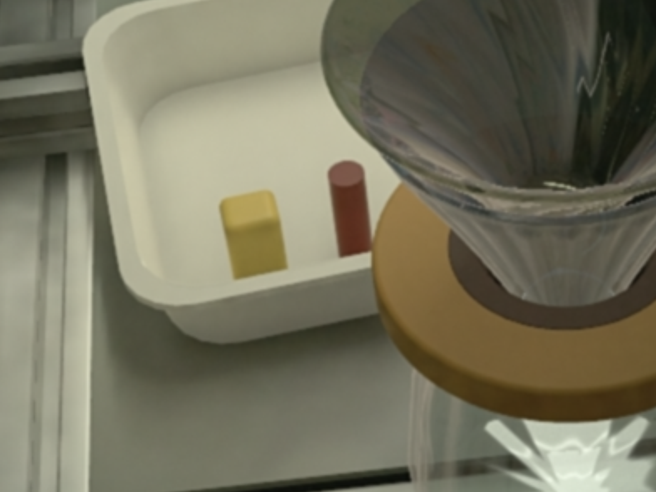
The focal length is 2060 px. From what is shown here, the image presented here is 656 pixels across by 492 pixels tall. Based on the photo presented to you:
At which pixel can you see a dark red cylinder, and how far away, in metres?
(353,183), 0.657 metres

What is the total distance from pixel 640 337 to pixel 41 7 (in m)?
0.371

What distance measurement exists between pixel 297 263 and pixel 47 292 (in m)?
0.089

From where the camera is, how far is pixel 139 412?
2.150ft

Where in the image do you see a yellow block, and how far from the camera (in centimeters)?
(255,230), 64.8 centimeters

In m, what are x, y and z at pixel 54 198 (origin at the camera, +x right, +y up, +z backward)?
(-0.099, 0.017, -0.745)

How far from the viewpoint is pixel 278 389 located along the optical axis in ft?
2.154

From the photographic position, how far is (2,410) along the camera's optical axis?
665 millimetres

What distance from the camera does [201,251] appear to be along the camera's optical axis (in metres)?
0.702

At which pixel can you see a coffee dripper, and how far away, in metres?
(579, 41), 0.526 metres

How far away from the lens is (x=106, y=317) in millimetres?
686

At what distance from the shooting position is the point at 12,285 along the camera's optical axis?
2.308 ft

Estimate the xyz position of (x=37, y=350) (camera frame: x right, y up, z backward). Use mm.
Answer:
(-97, -35, -691)

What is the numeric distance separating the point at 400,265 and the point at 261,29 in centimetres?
23.6

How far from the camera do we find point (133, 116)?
744 mm

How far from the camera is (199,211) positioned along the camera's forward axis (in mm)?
716
